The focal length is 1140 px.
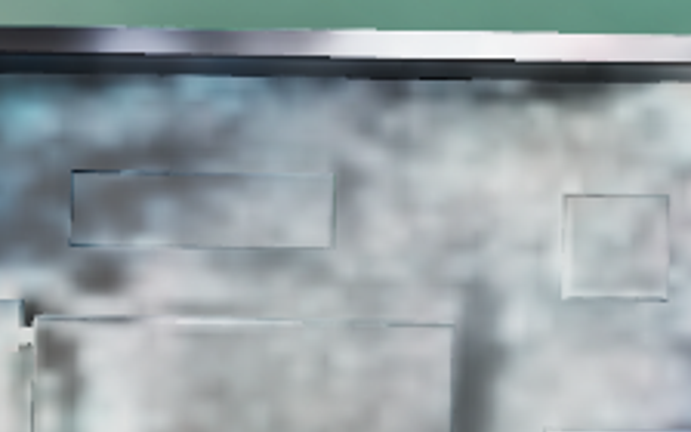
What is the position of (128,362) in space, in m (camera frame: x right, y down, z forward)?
(-0.014, 0.009, 0.074)

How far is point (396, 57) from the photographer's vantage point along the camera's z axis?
0.232ft

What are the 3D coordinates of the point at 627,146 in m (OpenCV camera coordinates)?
(0.019, -0.005, 0.074)

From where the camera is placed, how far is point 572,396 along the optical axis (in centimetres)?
7.4

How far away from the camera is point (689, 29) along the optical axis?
12.1 centimetres

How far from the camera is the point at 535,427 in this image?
7.5 cm

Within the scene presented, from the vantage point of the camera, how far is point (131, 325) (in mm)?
74

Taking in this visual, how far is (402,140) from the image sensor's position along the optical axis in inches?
2.96

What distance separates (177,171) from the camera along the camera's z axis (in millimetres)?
76

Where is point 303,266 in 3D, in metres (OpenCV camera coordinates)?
(-0.003, 0.003, 0.076)

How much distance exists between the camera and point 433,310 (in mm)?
75

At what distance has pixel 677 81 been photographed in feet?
0.250
